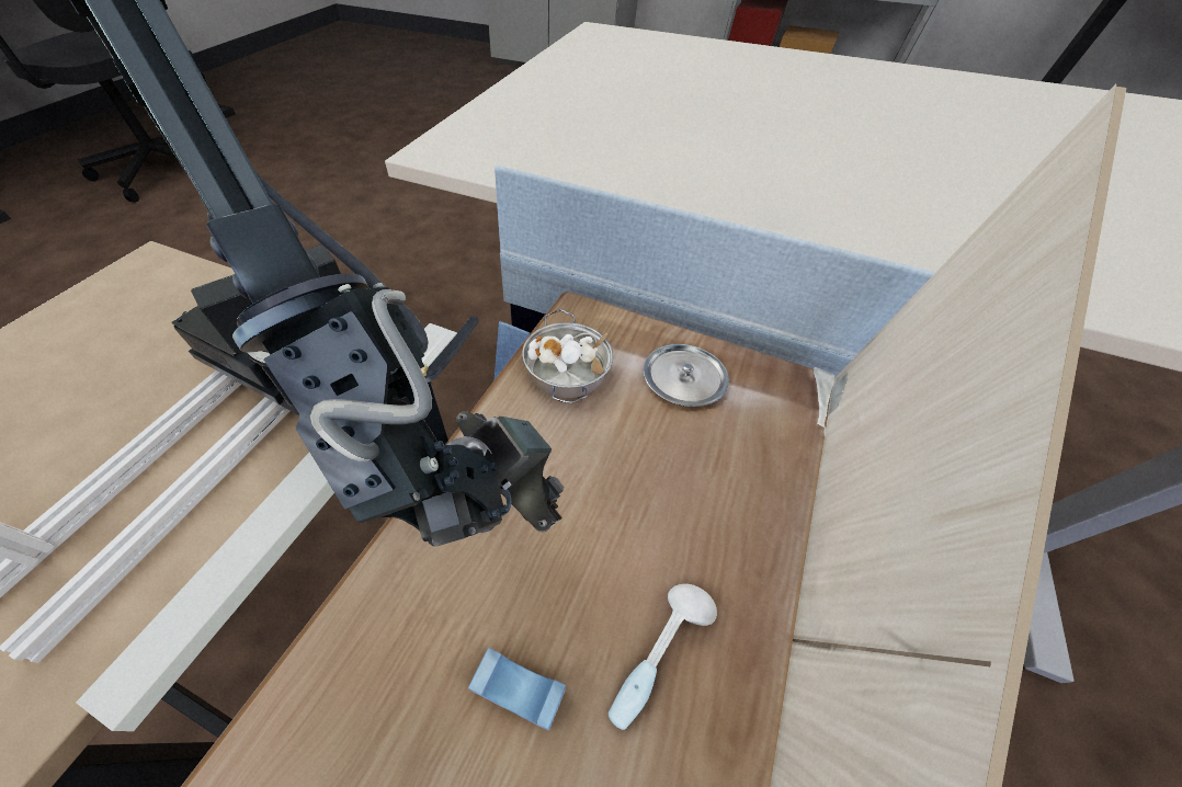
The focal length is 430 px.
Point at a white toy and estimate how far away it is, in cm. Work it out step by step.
Position in the image: (557, 356)
Edge pixels: (528, 349), (595, 353)
Span in pixels = √((595 - 528)² + (353 - 349)²) = 67 px
Physical span ≈ 7.7 cm
Distance from the camera = focal length · physical span / span in pixels = 430 · 7.7 / 67 = 49.4 cm
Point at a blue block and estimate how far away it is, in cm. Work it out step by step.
Position in the image: (496, 680)
Edge pixels: (478, 668), (557, 708)
Span in pixels = √((557 - 478)² + (708 - 668)²) = 89 px
Physical span ≈ 6.1 cm
Distance from the camera = focal length · physical span / span in pixels = 430 · 6.1 / 89 = 29.5 cm
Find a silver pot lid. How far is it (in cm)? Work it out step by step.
Position in the image: (679, 368)
Edge pixels: (643, 375), (728, 375)
Span in pixels = 728 - 643 = 85 px
Physical span ≈ 9.8 cm
Distance from the camera = focal length · physical span / span in pixels = 430 · 9.8 / 85 = 49.6 cm
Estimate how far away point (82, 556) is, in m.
0.39
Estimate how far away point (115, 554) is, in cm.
37.0
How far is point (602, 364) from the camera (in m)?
0.51
